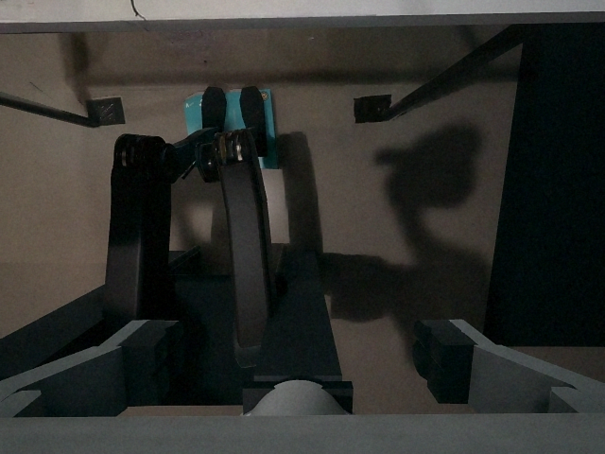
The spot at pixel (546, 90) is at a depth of 42 inches.
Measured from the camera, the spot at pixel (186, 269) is 40 inches away.
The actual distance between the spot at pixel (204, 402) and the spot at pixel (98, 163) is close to 39 inches.
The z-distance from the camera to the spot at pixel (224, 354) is 29 inches.
